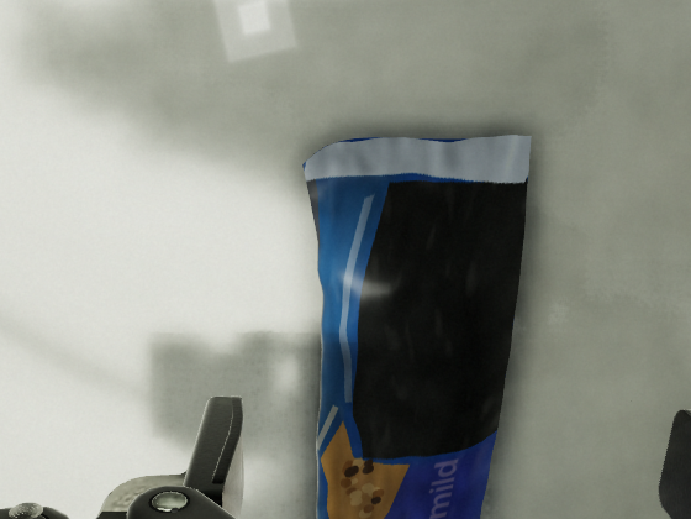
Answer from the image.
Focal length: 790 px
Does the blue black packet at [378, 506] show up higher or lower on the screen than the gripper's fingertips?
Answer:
lower
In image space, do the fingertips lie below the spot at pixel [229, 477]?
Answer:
no
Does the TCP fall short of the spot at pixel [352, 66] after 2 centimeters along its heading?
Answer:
yes
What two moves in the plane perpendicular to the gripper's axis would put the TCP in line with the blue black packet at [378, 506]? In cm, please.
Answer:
1.2 centimeters to the left, 3.6 centimeters down
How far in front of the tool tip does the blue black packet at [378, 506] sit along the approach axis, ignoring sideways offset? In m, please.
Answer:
0.022 meters
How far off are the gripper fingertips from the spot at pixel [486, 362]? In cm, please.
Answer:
3.0 centimeters
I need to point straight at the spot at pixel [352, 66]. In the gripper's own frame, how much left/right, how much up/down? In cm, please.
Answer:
1.9 centimeters to the left, 7.1 centimeters up
